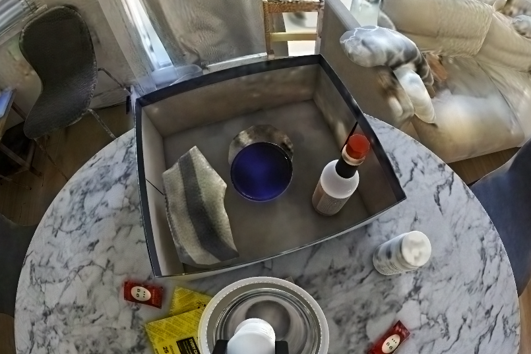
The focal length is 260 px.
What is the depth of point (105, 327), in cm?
31.6
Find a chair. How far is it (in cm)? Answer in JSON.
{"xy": [64, 63], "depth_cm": 96.6}
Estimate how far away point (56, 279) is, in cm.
34.2
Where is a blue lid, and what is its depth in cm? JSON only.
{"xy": [255, 163], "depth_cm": 36.0}
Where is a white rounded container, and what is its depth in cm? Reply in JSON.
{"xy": [244, 346], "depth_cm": 11.2}
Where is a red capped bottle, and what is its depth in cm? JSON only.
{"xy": [345, 175], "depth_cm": 28.7}
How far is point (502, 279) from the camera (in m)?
0.334
